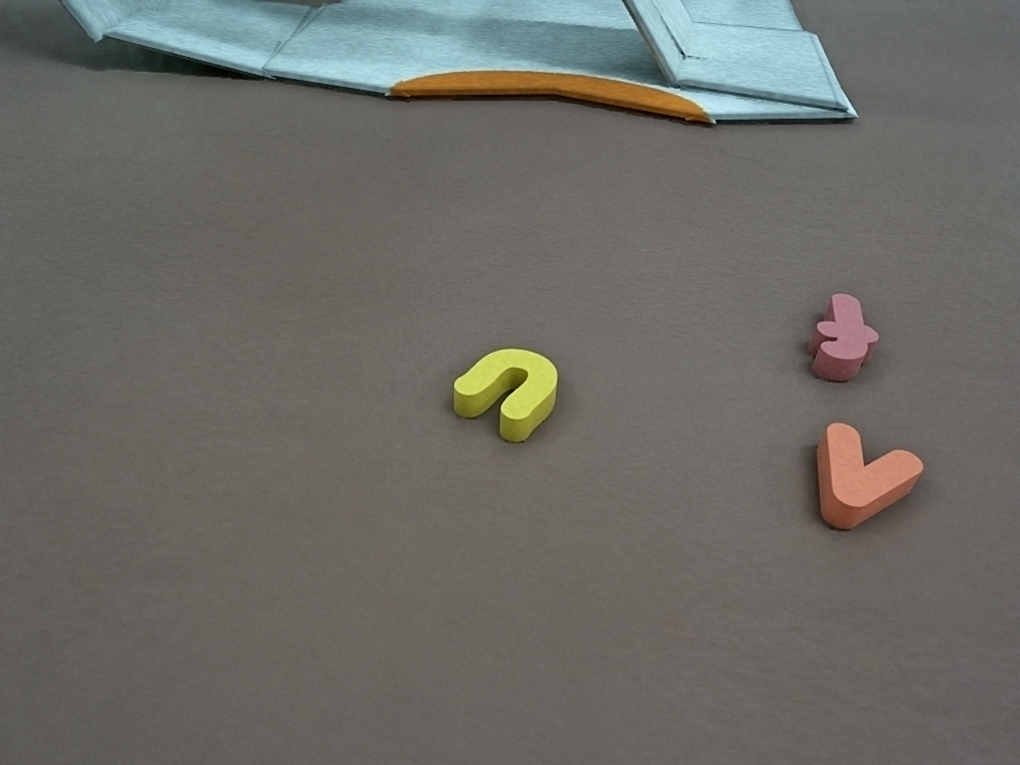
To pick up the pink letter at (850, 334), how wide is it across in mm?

17mm

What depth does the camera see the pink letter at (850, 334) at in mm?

207mm

